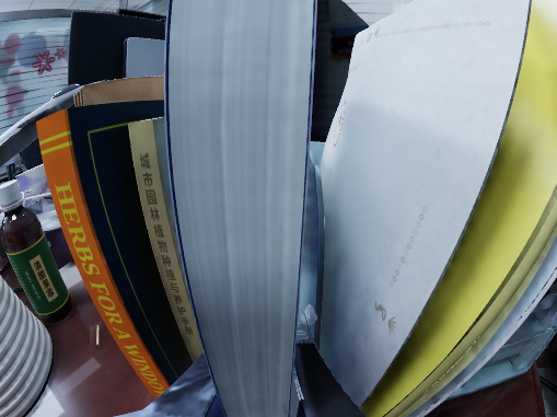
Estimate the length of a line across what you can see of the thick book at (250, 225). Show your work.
Actual size ≈ 1.7 cm
Edges: (175, 221), (305, 228)
Apparent size = √((305 − 175)² + (228 − 221)²) = 130 px
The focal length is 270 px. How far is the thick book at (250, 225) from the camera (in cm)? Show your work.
Distance = focal length × actual size / apparent size = 270 × 1.7 / 130 = 3.5 cm
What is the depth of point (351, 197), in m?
0.127
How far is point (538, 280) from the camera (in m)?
0.062
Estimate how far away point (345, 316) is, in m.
0.126
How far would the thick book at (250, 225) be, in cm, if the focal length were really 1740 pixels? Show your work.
Distance = focal length × actual size / apparent size = 1740 × 1.7 / 130 = 22.8 cm
